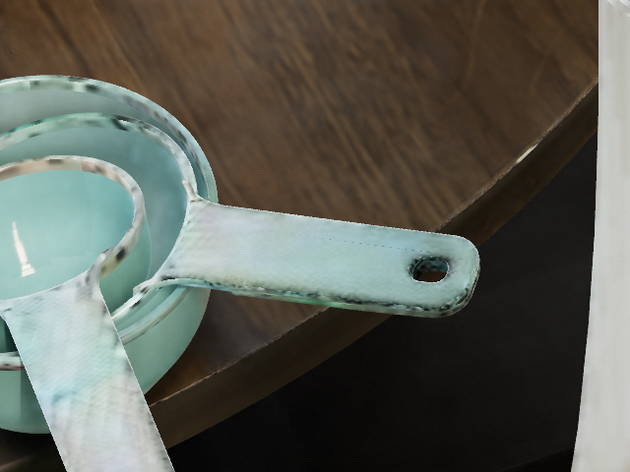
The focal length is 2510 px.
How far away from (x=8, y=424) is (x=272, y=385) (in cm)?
8.6

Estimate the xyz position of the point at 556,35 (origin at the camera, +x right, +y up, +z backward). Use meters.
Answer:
(0.069, 0.057, -0.720)

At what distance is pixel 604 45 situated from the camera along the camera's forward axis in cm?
33.5

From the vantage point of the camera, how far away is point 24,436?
644mm

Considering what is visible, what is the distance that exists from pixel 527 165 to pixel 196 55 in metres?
0.10

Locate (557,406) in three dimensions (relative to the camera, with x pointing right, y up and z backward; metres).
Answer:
(0.111, -0.078, -1.150)

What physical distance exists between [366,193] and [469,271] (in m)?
0.11

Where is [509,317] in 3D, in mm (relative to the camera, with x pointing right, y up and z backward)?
(92, -38, -1182)

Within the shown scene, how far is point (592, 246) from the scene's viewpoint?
1205 mm

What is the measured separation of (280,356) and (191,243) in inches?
2.88

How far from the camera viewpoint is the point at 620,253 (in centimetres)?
33.3

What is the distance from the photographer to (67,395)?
57.0cm

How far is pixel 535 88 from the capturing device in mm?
708

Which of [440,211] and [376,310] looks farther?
[440,211]

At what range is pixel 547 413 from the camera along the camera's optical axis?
1.15 m

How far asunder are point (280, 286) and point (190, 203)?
0.04 meters

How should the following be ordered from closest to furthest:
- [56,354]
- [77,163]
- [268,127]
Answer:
[56,354] < [77,163] < [268,127]

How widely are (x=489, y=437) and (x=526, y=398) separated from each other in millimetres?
27

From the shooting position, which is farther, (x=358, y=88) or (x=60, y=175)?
(x=358, y=88)

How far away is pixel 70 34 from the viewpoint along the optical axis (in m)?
0.73

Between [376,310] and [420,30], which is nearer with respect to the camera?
[376,310]

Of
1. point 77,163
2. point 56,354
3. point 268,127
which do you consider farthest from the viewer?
point 268,127

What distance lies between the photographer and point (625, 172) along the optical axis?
329mm
